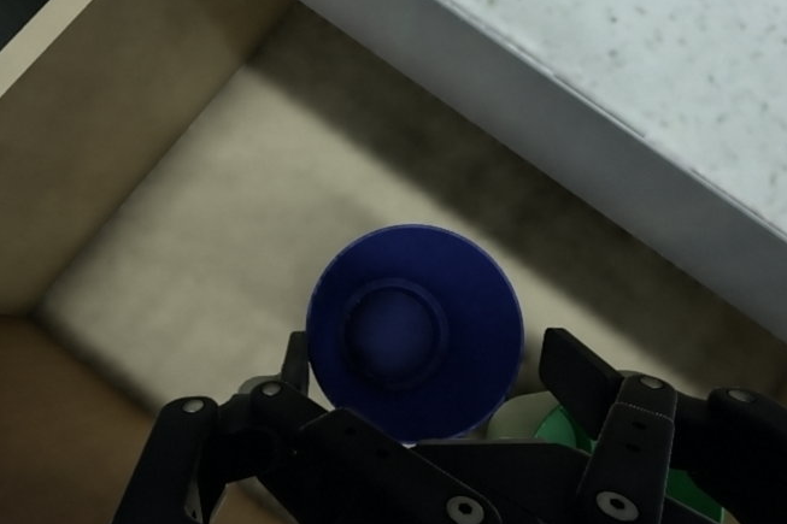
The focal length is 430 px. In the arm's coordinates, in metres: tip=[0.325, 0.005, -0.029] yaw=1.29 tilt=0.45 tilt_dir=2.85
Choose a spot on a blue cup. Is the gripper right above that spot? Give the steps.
Blue cup: at (427, 370)
Going straight down, the gripper lands at: (398, 338)
Gap right in the image ~ 0.011 m
Gap up in the image ~ -0.016 m
Image right, in the arm's axes = (cos(yaw), sin(yaw)) = (cos(1.29), sin(1.29)) = (0.277, 0.961)
Image up, in the arm's axes = (-sin(yaw), cos(yaw)) = (-0.961, 0.277)
Move = gap right * image right + gap up * image up = 0.011 * (0.277, 0.961) + (-0.016) * (-0.961, 0.277) = (0.018, 0.006) m
New position = tip + move = (0.325, 0.005) + (0.018, 0.006) = (0.343, 0.011) m
Distance to move = sqrt(0.018**2 + 0.006**2) = 0.019 m
Lined up (within 0.02 m)? 0.019 < 0.02, so yes
